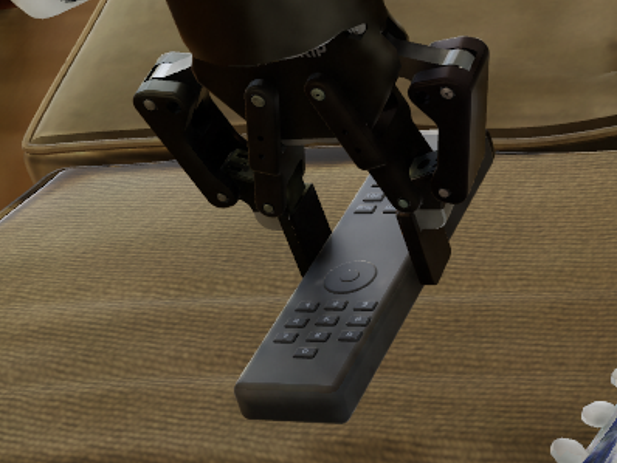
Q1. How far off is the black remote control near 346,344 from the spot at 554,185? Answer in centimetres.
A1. 27.4 centimeters

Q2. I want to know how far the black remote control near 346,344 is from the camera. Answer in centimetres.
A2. 71.9 centimeters

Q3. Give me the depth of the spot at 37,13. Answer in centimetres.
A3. 63.3 centimeters

